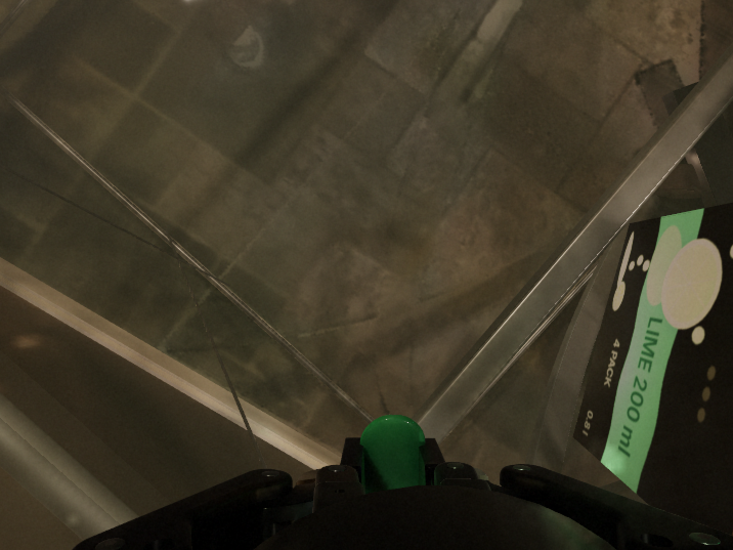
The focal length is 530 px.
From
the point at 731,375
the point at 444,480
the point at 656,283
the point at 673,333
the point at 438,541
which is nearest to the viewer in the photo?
the point at 438,541

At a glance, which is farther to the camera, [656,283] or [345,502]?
[656,283]

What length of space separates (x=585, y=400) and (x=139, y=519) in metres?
0.217

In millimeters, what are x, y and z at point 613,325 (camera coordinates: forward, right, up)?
(255, 118, -24)

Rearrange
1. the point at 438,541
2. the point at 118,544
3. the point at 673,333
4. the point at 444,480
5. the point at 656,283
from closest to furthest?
the point at 438,541
the point at 118,544
the point at 444,480
the point at 673,333
the point at 656,283

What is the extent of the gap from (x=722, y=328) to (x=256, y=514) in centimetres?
15.9

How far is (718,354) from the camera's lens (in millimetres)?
178

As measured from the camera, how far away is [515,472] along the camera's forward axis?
0.144 m

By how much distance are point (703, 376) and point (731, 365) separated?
0.044ft

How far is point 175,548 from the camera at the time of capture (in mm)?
104

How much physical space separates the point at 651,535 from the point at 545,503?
0.141 feet

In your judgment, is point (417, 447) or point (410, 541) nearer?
point (410, 541)

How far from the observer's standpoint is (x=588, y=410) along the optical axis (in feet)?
0.854

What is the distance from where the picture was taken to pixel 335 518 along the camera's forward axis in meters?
0.064

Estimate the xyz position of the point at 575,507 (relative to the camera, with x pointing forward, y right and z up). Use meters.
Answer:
(0.128, 0.050, -0.056)

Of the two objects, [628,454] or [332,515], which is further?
[628,454]

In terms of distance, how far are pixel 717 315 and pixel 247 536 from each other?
167 millimetres

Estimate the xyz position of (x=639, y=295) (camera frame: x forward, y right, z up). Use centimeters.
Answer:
(23.9, 12.2, -0.9)

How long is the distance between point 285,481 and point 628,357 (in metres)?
0.165

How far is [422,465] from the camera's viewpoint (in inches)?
6.75

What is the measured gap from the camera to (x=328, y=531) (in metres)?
0.061

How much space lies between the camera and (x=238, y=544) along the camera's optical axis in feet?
0.464

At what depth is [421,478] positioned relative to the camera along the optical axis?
0.177 metres
